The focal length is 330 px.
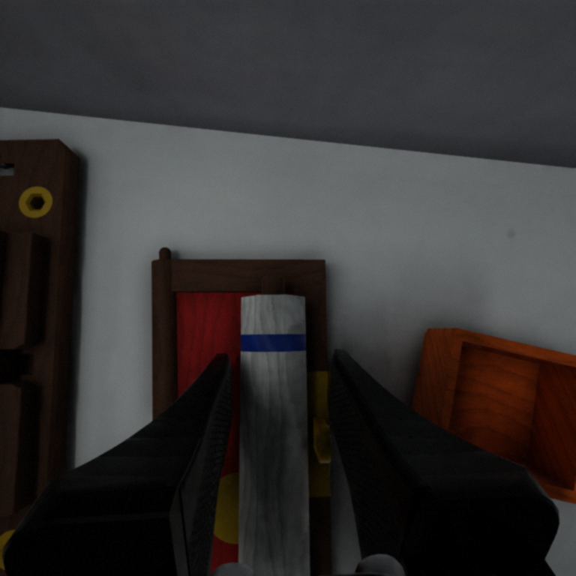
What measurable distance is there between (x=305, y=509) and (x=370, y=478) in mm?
51

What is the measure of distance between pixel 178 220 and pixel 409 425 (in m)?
0.126

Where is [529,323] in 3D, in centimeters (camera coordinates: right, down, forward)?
(10.9, 1.6, 15.0)

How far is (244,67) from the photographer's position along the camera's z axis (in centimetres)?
12.5

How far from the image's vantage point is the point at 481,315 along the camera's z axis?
0.492 ft

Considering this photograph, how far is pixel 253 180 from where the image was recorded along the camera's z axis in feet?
0.511

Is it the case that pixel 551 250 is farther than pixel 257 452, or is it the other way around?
pixel 551 250

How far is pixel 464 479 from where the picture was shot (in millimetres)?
54

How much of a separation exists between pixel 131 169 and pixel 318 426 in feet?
0.457

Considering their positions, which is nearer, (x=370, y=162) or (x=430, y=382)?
(x=430, y=382)

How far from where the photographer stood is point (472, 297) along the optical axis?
0.495 ft

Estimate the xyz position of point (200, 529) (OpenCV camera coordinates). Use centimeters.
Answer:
(-1.8, 5.0, 6.8)

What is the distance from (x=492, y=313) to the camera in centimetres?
15.0

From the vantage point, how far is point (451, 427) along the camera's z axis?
0.140m

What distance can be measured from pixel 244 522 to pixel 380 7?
0.167 metres

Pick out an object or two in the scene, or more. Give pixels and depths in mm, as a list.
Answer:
- whitish-grey cylinder [262,507]: 107 mm

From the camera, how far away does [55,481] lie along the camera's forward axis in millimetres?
53
